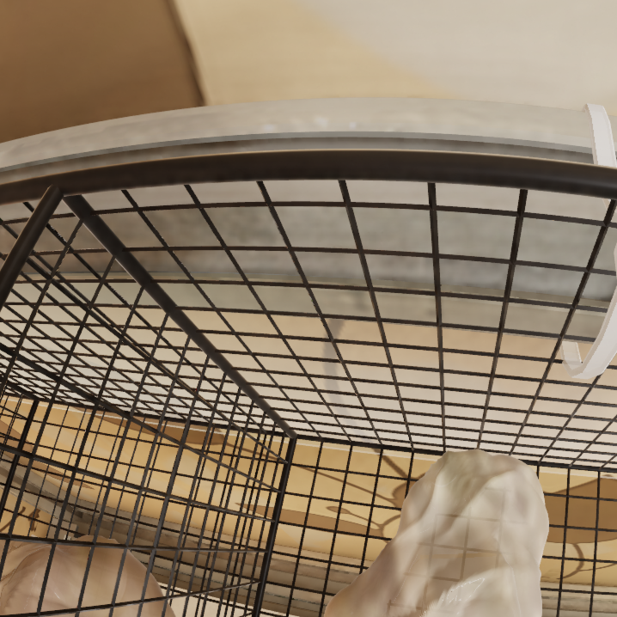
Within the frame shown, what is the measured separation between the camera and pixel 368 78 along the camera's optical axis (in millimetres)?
90

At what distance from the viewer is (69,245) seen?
71 millimetres

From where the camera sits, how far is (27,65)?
0.101m

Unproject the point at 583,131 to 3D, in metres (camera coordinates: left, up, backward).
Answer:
(-0.043, 0.030, -0.076)

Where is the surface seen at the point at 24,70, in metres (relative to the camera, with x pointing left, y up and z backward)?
(0.063, 0.054, -0.102)

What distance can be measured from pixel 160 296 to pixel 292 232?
2.8 centimetres

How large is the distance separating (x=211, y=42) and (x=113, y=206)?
34mm

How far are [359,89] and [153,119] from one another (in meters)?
0.041

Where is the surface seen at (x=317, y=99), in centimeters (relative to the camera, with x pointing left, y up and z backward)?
(-0.1, 3.8, -9.4)

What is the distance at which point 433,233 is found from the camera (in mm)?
62

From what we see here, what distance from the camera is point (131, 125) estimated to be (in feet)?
0.340

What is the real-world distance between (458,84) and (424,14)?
0.047 ft

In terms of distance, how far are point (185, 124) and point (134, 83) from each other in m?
0.017

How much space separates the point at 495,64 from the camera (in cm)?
8.1

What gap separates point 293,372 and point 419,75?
66mm

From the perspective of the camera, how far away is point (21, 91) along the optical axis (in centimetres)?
10.7

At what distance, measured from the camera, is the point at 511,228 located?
0.070m

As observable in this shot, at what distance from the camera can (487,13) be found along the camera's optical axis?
0.242ft
